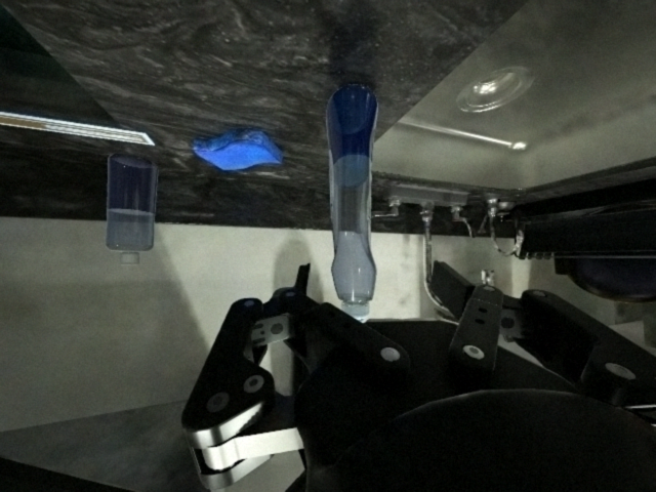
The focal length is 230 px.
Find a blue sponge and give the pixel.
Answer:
[228, 154]

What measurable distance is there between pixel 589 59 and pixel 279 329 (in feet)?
2.006

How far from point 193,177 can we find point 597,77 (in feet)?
2.532

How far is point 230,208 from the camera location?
0.499m

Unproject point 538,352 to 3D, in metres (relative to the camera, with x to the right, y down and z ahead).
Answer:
(0.096, 0.048, 0.104)

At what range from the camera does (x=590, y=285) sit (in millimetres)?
579

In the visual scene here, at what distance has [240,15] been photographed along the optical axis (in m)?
0.160

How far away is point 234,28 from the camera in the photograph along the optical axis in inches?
6.62

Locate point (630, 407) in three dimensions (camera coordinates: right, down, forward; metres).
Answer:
(0.084, 0.045, 0.063)

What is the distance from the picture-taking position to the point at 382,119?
27.9 cm

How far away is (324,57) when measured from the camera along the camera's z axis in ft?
0.634

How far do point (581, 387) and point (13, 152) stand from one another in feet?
2.260

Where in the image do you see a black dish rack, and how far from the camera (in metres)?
(565, 226), 0.617 metres

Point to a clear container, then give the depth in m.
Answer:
(129,216), 0.372 m

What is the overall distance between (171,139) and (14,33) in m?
0.263

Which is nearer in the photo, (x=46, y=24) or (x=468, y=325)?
(x=468, y=325)

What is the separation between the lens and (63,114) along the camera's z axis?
0.888ft

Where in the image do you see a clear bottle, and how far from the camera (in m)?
(346,133), 0.213 m

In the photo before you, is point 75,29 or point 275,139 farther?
point 275,139

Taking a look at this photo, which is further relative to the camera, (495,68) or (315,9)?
(495,68)

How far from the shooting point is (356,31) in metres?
0.170
